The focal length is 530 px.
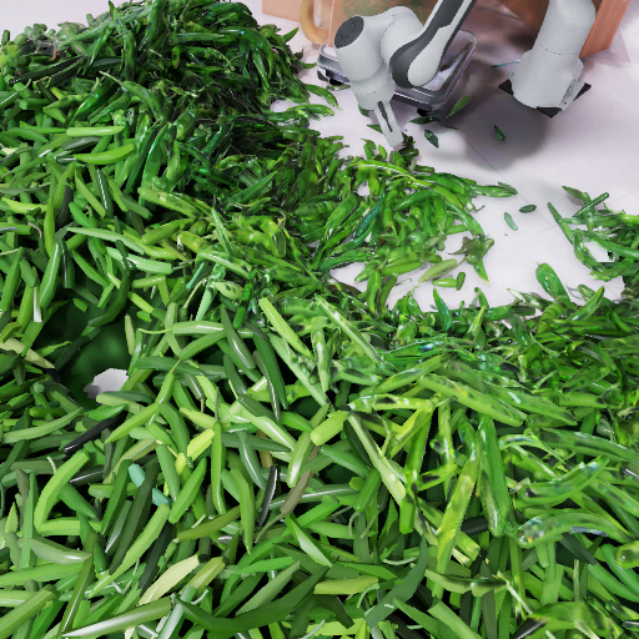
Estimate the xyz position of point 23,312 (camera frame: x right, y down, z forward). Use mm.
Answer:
(-458, -11, 824)

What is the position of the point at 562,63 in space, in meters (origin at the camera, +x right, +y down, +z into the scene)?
(0.599, -0.633, 1.317)

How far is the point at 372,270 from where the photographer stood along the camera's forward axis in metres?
1.055

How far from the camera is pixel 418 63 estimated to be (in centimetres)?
101.3

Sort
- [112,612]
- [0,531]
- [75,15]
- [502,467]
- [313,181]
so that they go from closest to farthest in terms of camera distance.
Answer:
[112,612] → [0,531] → [502,467] → [313,181] → [75,15]

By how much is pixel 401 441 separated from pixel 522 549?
209 millimetres

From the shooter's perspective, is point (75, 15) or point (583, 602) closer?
point (583, 602)

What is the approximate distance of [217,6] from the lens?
48.46 inches

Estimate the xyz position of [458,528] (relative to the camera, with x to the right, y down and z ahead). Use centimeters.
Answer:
(17.1, 25.6, 65.4)

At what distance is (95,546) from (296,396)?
0.291m

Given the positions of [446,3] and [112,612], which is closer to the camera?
[112,612]

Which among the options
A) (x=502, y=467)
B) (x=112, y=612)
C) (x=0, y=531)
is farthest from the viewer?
(x=502, y=467)

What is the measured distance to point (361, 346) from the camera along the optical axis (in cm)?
76.0

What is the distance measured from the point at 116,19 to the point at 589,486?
1234 millimetres

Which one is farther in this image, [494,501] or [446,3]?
[446,3]

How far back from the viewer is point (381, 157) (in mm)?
1221

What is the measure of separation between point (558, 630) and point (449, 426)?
26.7 centimetres

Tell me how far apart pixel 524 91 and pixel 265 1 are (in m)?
0.789

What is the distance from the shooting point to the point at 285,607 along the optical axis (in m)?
0.586

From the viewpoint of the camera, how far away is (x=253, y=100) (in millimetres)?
1311

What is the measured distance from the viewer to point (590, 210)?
1.172 meters

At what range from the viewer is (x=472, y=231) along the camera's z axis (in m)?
1.122

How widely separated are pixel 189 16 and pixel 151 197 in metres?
0.565
